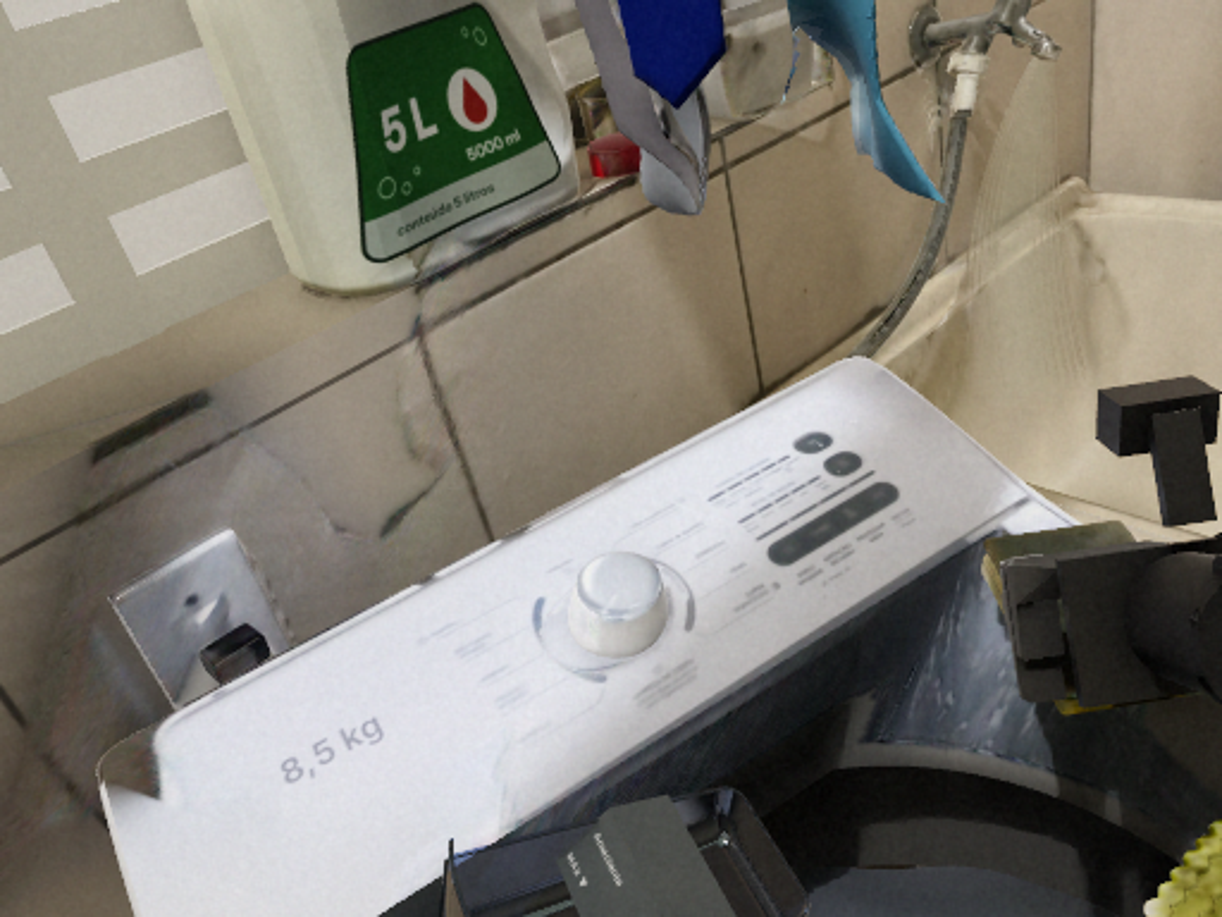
required jaw opening for the washing machine knob at 607,600: 5.5cm.
